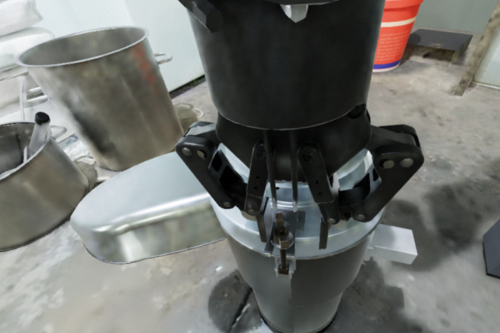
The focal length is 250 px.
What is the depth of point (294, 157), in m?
0.117
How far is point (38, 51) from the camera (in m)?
0.858
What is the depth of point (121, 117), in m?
0.845
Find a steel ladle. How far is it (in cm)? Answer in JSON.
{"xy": [37, 143], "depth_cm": 75.8}
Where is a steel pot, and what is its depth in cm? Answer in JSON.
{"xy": [74, 74], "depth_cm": 72.3}
